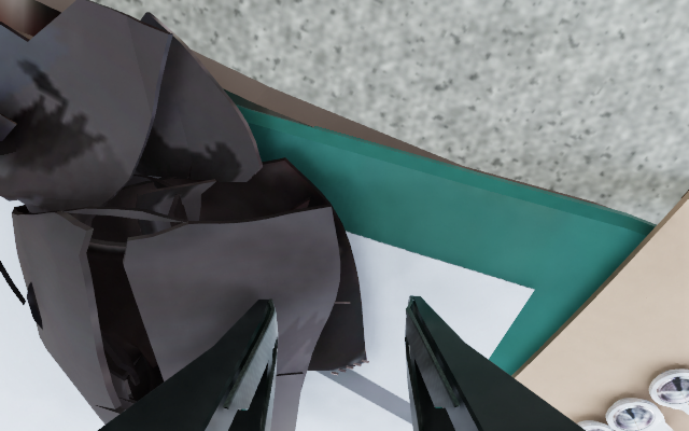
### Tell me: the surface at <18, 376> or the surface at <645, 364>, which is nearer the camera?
The surface at <645, 364>.

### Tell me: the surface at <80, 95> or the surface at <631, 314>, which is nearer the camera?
The surface at <80, 95>.

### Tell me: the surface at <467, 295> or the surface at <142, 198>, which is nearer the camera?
The surface at <142, 198>.

